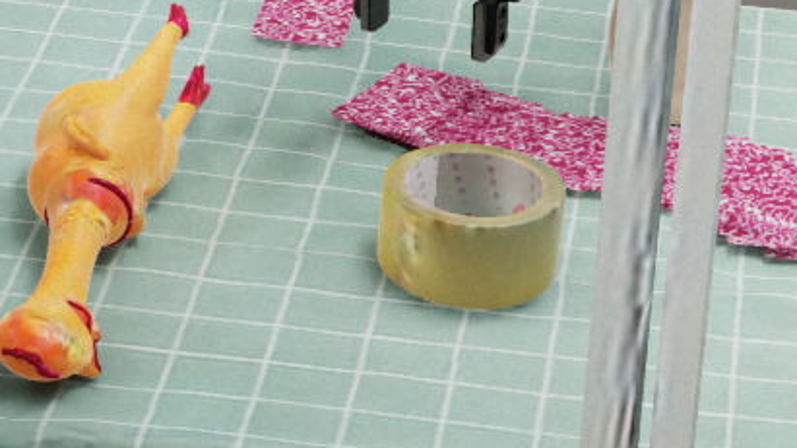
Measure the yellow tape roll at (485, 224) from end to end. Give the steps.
Actual span ≈ 9.8 cm
Endpoints: (380, 216), (562, 236)
Span in the image = √((562 − 380)² + (236 − 216)²) = 183 px
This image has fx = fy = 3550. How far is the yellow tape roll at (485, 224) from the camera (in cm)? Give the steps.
Depth = focal length × actual span / span in the image = 3550 × 9.8 / 183 = 190.1 cm
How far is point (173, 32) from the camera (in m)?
1.99
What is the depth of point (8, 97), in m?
2.05
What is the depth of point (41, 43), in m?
2.12
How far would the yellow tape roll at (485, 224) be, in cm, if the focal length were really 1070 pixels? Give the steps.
Depth = focal length × actual span / span in the image = 1070 × 9.8 / 183 = 57.3 cm
